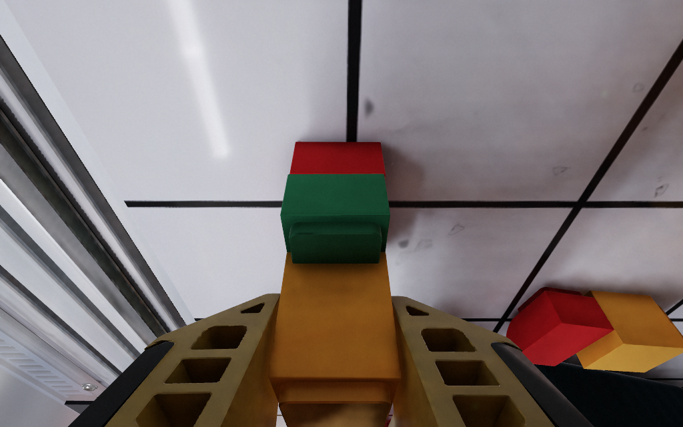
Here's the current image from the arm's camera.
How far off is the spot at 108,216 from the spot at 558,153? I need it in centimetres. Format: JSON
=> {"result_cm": 22.4}
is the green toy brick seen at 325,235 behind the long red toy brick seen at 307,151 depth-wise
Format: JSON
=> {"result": false}
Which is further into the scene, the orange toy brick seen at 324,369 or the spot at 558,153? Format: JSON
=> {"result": "spot at 558,153"}
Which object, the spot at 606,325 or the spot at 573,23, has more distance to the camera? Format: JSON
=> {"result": "spot at 606,325"}
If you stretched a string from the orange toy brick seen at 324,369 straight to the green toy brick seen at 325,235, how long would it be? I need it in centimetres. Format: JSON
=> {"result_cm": 3.4}
